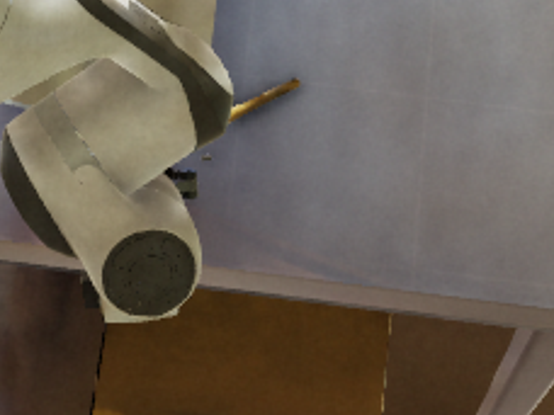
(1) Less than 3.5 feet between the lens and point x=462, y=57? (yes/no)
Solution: no
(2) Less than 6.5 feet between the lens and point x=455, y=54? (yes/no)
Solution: yes
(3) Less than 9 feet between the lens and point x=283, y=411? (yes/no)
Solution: yes
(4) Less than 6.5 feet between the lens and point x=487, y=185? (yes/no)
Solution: yes
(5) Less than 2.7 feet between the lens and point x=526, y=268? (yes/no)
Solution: no
